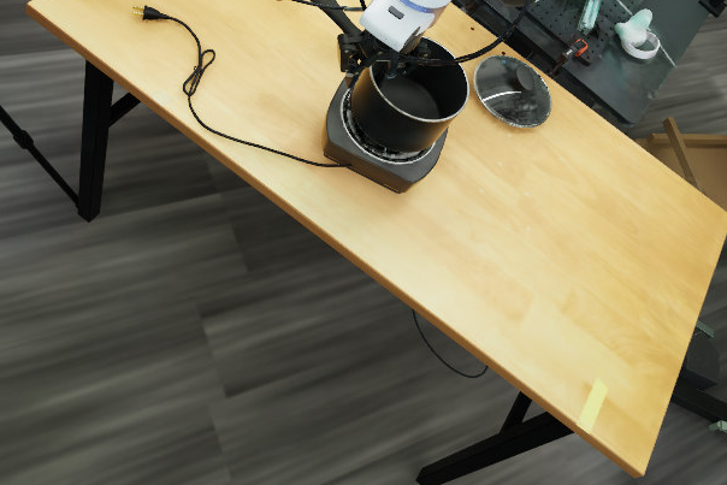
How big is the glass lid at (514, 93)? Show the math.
Actual size ≈ 16.7 cm
Edge pixels: (481, 60), (543, 122)
Size in the image = √((543 - 481)² + (122 - 60)²) = 88 px
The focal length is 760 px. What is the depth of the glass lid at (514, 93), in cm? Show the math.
Distance from the camera = focal length · actual size / size in the image = 760 · 16.7 / 88 = 144.2 cm
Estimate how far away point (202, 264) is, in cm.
184.9
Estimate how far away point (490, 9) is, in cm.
158.9
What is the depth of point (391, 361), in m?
1.899
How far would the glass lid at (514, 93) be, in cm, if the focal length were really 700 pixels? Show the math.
Distance from the camera = focal length · actual size / size in the image = 700 · 16.7 / 88 = 132.8 cm
